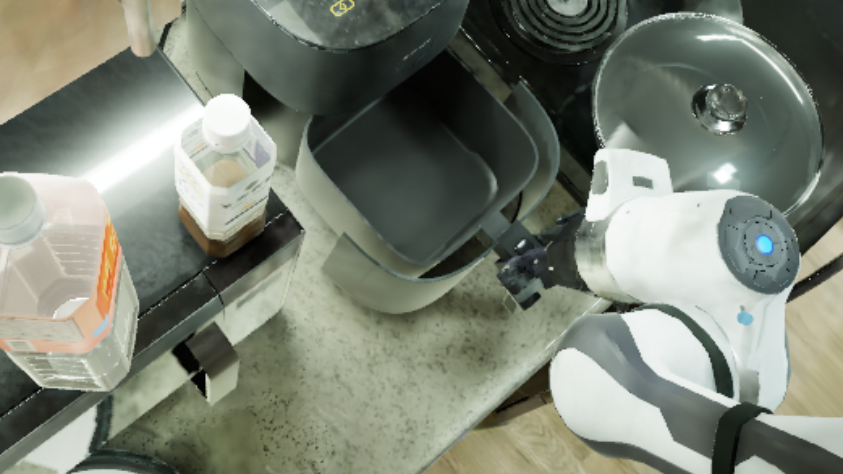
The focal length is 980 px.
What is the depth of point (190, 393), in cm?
103.4
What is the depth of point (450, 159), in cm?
115.7
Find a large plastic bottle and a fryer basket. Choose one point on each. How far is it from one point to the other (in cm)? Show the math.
Large plastic bottle: pixel (52, 293), depth ≈ 53.0 cm
Fryer basket: pixel (395, 219), depth ≈ 112.0 cm
Difference across the image ≈ 21.0 cm
Depth difference = 112.0 - 53.0 = 59.0 cm
Total distance = sqrt(difference across the image^2 + depth difference^2) = sqrt(21.0^2 + 59.0^2) = 62.6 cm
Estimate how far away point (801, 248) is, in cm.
112.1
